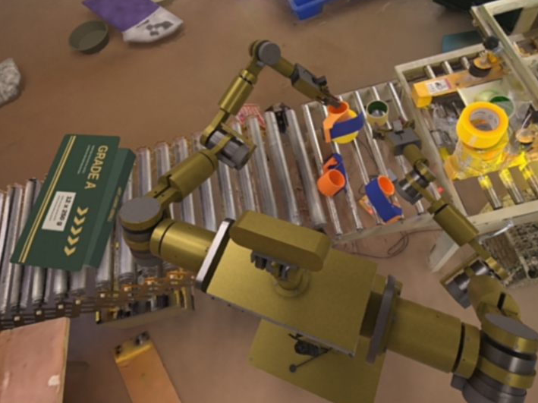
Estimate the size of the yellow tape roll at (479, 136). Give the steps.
Actual size ~ 13.1 cm
Opposite edges: (471, 146), (492, 104)
Size in pixels = sqrt((492 - 471)**2 + (146 - 104)**2) = 47 px
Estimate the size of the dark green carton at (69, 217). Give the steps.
Actual size ~ 50.7 cm
Opposite edges: (52, 268), (97, 135)
Size in pixels = sqrt((97 - 52)**2 + (268 - 135)**2) = 140 px
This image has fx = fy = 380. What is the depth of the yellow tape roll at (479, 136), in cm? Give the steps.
Distance = focal length * actual size / size in pixels = 380 * 13.1 / 47 = 105.9 cm
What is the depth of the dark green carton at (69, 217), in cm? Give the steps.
Distance = focal length * actual size / size in pixels = 380 * 50.7 / 140 = 137.6 cm
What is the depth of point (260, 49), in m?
1.06
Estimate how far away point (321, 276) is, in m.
0.71
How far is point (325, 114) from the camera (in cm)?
147.6
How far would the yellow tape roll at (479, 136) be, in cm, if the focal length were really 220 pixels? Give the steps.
Distance = focal length * actual size / size in pixels = 220 * 13.1 / 47 = 61.3 cm
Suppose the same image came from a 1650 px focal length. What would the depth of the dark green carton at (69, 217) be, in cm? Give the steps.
Distance = focal length * actual size / size in pixels = 1650 * 50.7 / 140 = 597.5 cm
